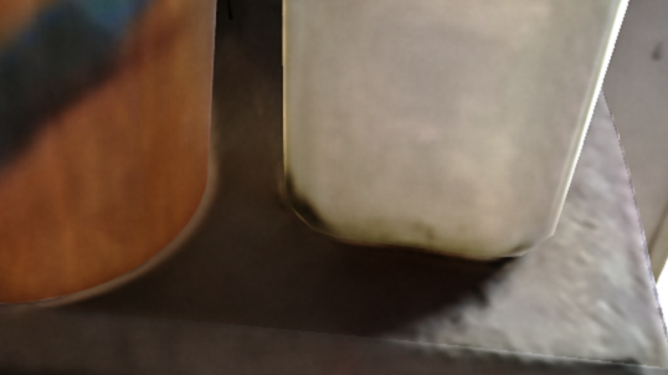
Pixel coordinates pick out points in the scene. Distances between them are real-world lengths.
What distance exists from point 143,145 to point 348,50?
129 mm

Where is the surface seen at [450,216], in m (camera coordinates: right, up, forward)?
(0.075, -0.019, 0.541)

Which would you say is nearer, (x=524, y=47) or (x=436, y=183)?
(x=524, y=47)

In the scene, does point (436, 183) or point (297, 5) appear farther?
point (436, 183)

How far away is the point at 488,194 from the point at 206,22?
0.662ft

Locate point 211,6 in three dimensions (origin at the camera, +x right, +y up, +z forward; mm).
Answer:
(-73, 107, 497)

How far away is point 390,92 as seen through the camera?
0.48 metres

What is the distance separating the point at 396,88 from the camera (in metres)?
0.48

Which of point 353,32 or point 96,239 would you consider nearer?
point 353,32

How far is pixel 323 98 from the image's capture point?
48.8 centimetres

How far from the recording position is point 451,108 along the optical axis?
18.97 inches

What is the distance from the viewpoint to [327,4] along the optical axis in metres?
0.45

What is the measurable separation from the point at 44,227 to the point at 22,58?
0.12 metres

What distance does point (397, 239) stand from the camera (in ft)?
1.85

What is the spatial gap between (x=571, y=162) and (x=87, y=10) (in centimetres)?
29.9

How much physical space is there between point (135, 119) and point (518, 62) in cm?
21.2

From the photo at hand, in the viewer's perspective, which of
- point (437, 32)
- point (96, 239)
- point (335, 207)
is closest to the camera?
point (437, 32)

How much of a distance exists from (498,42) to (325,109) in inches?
4.24

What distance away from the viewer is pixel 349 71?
18.51 inches

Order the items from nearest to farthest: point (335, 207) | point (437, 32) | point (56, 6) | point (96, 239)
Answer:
point (56, 6), point (437, 32), point (96, 239), point (335, 207)

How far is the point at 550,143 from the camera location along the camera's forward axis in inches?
19.50

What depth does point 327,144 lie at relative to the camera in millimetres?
511

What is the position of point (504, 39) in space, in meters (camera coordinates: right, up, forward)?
(0.091, 0.079, 0.447)
